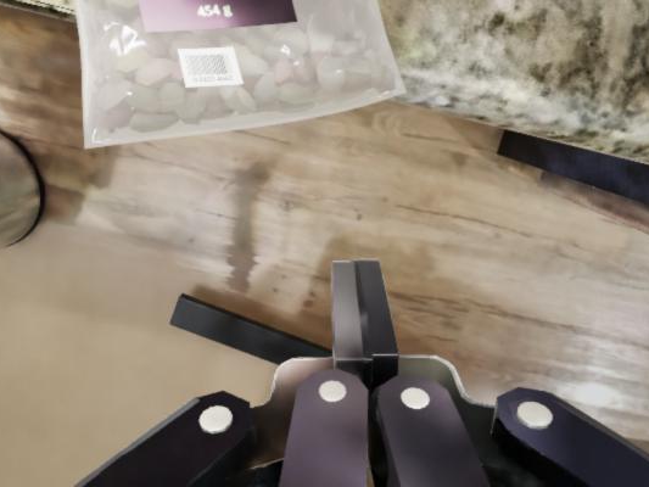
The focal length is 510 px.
### Tell me the distance from the camera to point (15, 155).
1.088 m

### Checking: how far is point (392, 340) from my camera right now?
0.096 m

### what depth is point (301, 386) at
0.087 m

### is point (374, 449) nearer to camera compared to point (576, 10)
Yes or no?
Yes

### Can you measure point (301, 386) to point (576, 10)?
0.260 m

